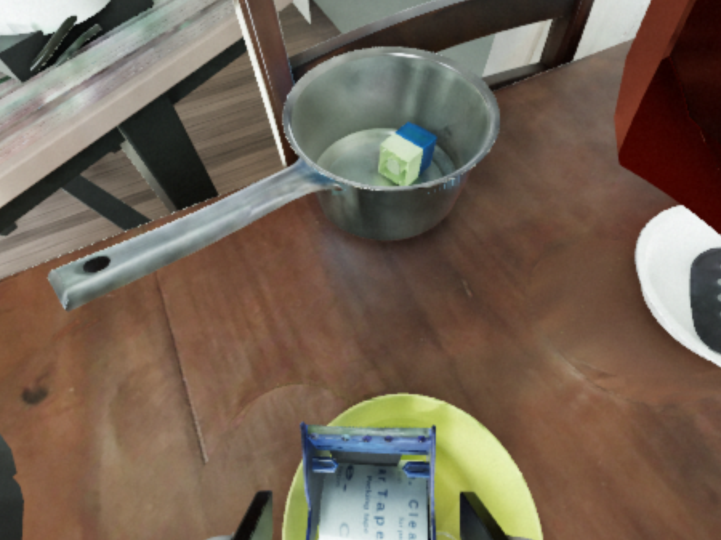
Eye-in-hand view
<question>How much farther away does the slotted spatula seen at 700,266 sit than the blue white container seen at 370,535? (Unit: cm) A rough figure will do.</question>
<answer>12cm</answer>
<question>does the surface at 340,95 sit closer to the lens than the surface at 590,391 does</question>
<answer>No</answer>
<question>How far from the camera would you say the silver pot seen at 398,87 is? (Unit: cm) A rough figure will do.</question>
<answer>31cm</answer>
